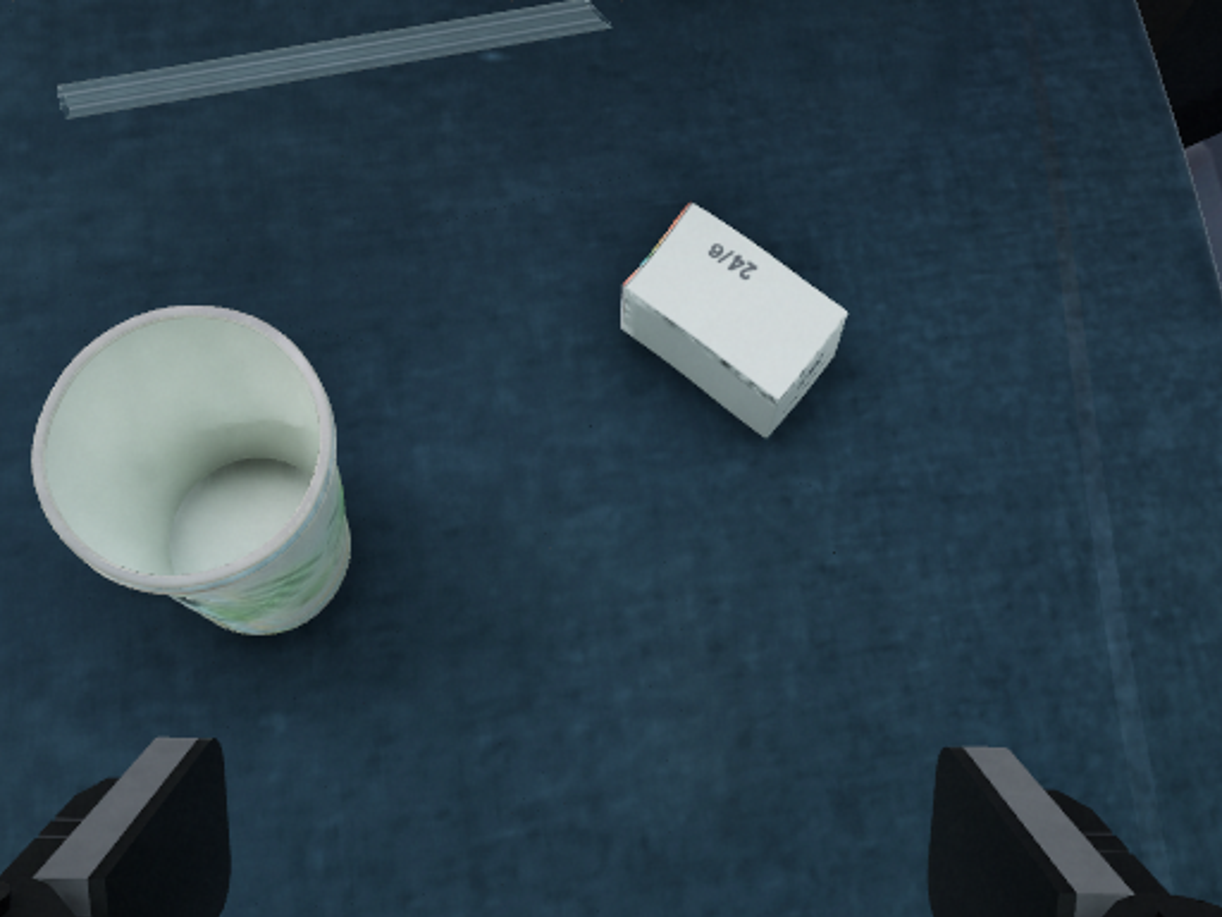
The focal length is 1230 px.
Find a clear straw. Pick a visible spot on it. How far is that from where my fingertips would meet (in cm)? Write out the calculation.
Where the fingertips would meet: pixel (576, 795), depth ~ 15.4 cm
Clear straw: pixel (106, 94), depth ~ 40.4 cm
Forward = object depth - fingertip depth = 40.4 - 15.4 = 25.0 cm
Right of the fingertips ~ -14.7 cm
Down from the fingertips ~ -18.5 cm
Distance = sqrt(forward**2 + right**2 + down**2) = sqrt(25.0**2 + (-14.7)**2 + (-18.5)**2) = 34.4 cm
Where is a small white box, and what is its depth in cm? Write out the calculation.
Location: (688, 287)
Edges: (649, 255), (813, 380)
Span in the image = sqrt((813 - 649)**2 + (380 - 255)**2) = 206 px
True span ~ 6.2 cm
Depth = focal length * true span / span in the image = 1230 * 6.2 / 206 = 37.0 cm
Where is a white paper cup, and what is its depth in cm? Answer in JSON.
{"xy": [215, 426], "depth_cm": 35.0}
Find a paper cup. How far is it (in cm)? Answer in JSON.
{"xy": [292, 579], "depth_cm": 31.7}
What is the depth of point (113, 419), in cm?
31.8
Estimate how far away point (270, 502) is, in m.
0.365
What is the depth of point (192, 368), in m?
0.322
